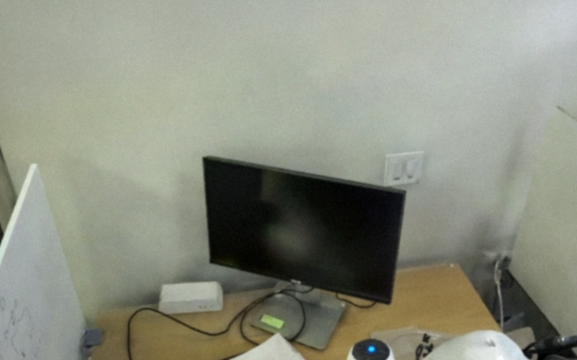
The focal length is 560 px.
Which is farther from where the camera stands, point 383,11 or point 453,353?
point 383,11

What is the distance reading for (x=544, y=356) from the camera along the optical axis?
7.722 feet

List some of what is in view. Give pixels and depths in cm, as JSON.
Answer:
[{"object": "black computer monitor", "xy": [278, 223], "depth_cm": 147.2}, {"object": "small white box", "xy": [197, 301], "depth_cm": 166.2}]

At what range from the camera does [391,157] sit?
1660mm

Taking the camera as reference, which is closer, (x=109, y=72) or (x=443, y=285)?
(x=109, y=72)

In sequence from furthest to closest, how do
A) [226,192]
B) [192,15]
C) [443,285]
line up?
[443,285], [226,192], [192,15]

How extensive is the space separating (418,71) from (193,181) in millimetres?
699

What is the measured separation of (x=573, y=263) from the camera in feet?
5.025

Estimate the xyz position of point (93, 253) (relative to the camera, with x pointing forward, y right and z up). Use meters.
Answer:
(1.676, -0.576, -0.217)

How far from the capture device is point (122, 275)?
174.0 centimetres

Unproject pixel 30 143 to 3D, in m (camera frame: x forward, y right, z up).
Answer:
(1.457, -0.659, 0.093)

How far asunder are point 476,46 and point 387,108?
0.291 m

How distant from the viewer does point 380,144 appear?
1.636m

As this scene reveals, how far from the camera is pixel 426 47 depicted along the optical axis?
1493mm

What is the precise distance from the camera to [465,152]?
5.593 feet

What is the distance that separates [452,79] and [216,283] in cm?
91.6

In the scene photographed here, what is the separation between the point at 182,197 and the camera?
63.86 inches

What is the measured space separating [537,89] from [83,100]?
1262 mm
